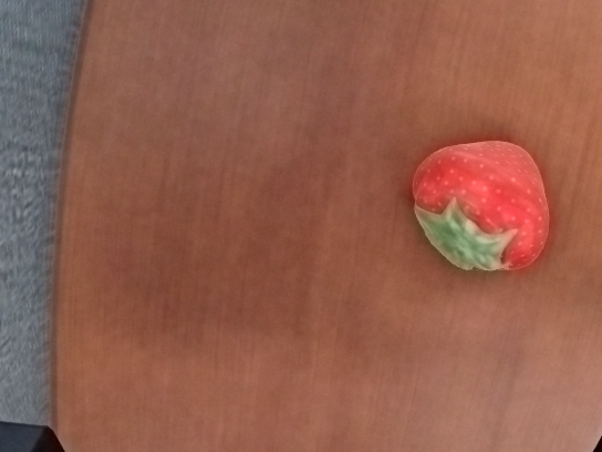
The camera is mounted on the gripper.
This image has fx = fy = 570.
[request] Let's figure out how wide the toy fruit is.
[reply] ~3.7 cm
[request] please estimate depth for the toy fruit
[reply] ~14.9 cm
